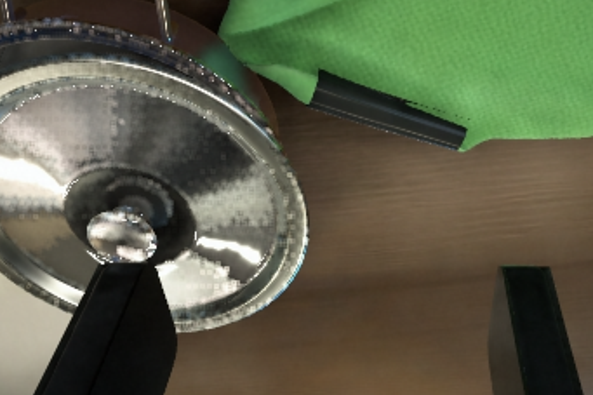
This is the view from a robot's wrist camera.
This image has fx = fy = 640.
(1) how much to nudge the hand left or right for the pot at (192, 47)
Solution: Left: 4.0 cm
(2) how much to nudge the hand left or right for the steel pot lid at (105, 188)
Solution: Left: 6.7 cm
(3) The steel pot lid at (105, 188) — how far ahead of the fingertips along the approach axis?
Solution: 6.4 cm
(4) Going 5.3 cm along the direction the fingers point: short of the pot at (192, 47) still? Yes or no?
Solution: Yes
